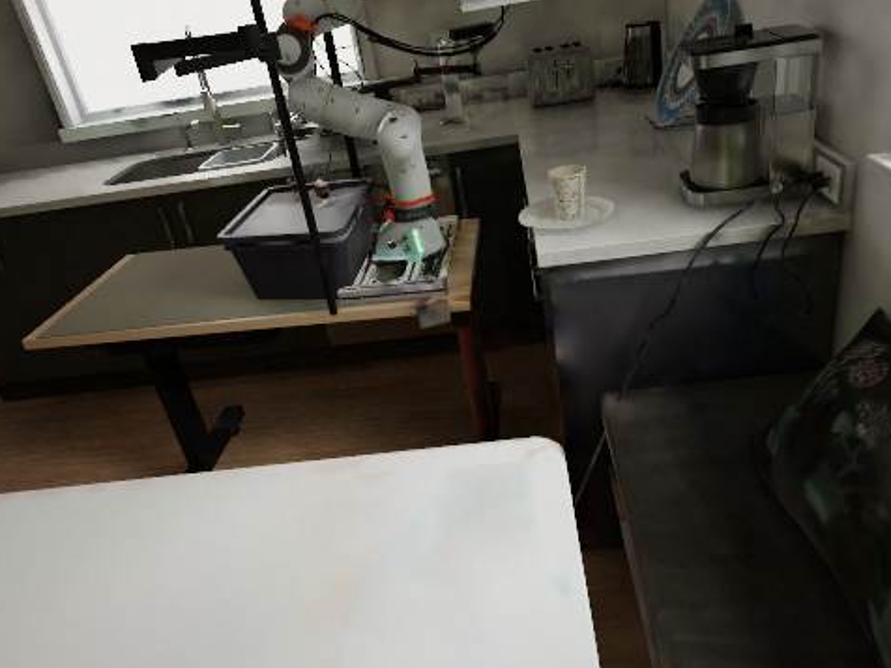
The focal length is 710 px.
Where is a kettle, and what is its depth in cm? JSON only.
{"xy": [644, 73], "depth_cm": 272.9}
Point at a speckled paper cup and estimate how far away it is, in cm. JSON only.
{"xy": [569, 197], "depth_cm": 164.1}
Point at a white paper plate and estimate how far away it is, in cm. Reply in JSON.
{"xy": [528, 217], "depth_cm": 171.5}
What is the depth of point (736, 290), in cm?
158.6
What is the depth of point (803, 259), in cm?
154.3
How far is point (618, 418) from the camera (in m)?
1.62
